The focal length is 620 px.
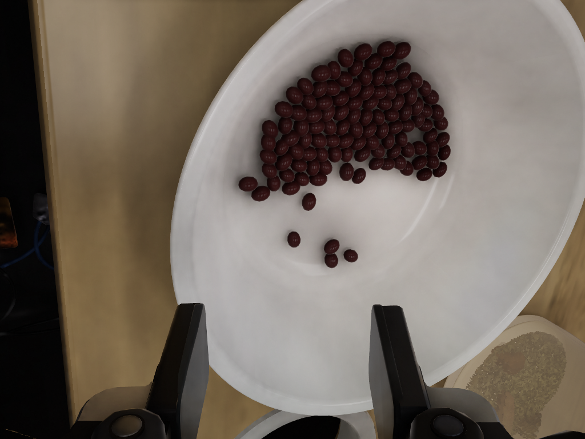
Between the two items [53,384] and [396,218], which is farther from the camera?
[53,384]

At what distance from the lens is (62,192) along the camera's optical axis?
197 millimetres

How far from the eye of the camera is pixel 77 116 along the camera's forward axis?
0.619 ft

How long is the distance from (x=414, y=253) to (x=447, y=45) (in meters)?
0.09

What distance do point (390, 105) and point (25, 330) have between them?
0.96m

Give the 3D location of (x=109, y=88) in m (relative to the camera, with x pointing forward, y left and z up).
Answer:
(0.190, 0.056, 0.040)

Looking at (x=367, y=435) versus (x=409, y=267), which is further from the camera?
(x=367, y=435)

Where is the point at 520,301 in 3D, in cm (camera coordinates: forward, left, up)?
(24.3, -9.0, -3.2)

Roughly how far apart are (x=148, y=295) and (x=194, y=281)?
0.192ft

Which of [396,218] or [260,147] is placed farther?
[396,218]

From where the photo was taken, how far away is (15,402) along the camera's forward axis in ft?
3.53

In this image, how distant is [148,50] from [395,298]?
13.7 cm

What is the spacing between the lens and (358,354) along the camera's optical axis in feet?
0.78

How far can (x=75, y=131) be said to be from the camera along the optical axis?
0.19 m

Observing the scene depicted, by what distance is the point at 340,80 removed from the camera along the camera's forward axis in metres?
0.21

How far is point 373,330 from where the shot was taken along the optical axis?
141mm

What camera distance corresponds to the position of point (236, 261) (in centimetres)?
22.0
